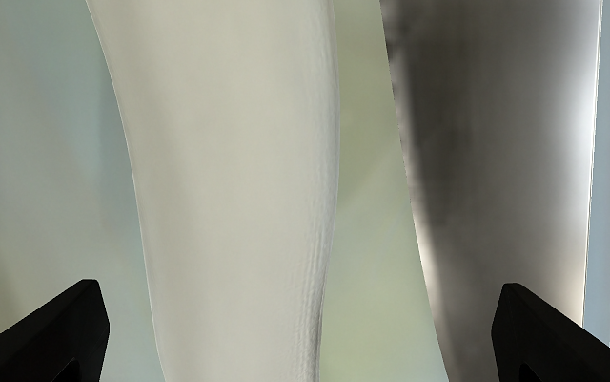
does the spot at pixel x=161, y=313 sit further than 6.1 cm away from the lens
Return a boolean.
True

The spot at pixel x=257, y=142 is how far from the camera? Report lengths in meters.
0.099 m

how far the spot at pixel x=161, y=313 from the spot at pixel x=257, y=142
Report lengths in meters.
0.049 m

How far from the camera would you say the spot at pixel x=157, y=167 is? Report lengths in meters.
0.103 m

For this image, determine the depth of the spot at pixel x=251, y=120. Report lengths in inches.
3.8 in

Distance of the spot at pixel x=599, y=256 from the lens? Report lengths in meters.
0.162 m

